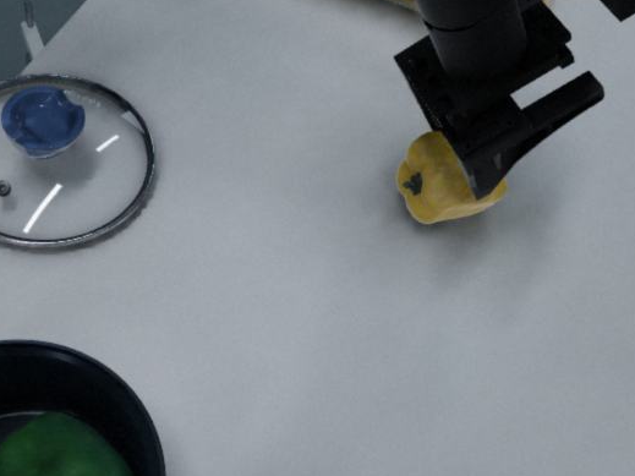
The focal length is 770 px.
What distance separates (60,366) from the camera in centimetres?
45.5

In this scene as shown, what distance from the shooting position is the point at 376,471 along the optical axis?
538 mm

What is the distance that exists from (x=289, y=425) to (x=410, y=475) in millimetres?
92

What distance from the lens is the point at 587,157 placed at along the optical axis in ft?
2.459

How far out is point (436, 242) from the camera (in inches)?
25.85

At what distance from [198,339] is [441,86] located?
25.0 cm

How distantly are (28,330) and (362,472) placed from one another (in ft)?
0.845

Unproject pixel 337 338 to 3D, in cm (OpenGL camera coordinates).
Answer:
(1.4, -7.7, -58.7)

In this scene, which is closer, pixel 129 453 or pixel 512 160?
pixel 129 453

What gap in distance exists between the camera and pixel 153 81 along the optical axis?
68.4 cm

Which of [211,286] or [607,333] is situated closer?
[211,286]

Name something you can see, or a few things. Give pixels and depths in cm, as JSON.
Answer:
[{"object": "clear glass pot lid", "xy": [81, 162], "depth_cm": 59.1}]

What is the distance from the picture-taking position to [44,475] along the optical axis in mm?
419

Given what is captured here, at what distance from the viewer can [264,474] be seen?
0.519 meters

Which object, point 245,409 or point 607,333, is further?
point 607,333

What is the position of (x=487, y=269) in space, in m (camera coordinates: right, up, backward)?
(0.141, -0.027, -0.653)

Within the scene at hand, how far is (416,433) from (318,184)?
22.6cm

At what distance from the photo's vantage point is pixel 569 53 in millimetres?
515
